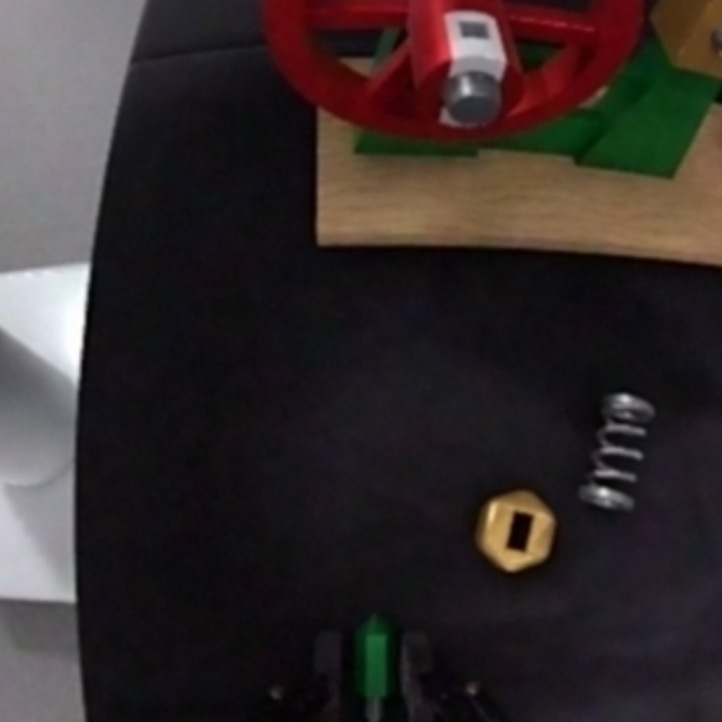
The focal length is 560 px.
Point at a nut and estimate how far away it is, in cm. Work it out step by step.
Location: (540, 538)
Endpoints: (505, 570), (525, 490)
Size in pixels = √((525 - 505)² + (570 - 490)²) = 82 px
Real size ≈ 2.8 cm
Depth = focal length · real size / size in pixels = 560 · 2.8 / 82 = 19.1 cm
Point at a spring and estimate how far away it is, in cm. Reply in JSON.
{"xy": [615, 405], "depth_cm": 18.3}
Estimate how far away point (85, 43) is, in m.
1.17
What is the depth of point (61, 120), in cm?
111.2
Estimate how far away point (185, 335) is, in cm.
21.0
